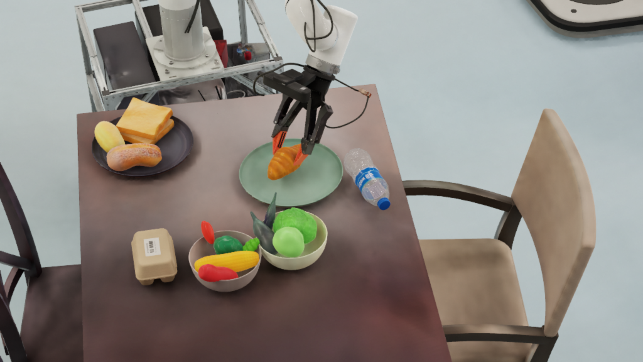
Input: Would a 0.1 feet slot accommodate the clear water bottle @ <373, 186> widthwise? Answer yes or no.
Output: no
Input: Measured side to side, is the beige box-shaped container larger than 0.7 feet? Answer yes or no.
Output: no
